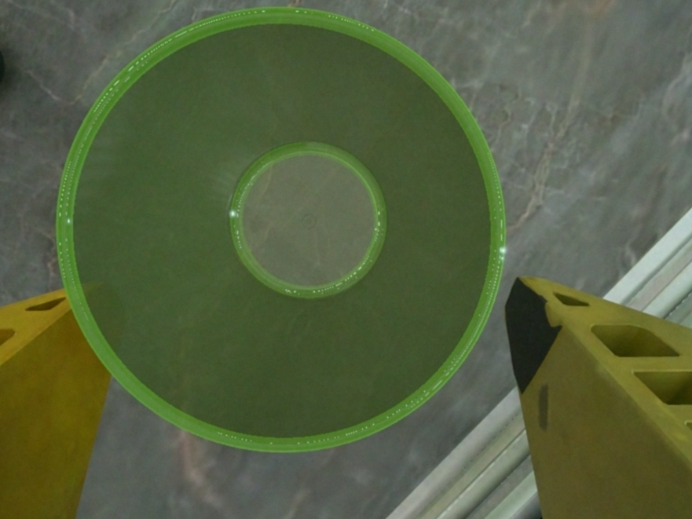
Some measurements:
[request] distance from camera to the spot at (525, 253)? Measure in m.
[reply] Somewhere near 0.175 metres.
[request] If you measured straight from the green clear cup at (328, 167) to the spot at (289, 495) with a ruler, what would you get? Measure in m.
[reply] It comes to 0.138 metres.
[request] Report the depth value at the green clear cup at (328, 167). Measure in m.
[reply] 0.160 metres or so.
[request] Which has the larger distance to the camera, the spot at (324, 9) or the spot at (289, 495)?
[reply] It's the spot at (289, 495).
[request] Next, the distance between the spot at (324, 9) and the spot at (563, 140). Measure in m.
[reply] About 0.108 metres.
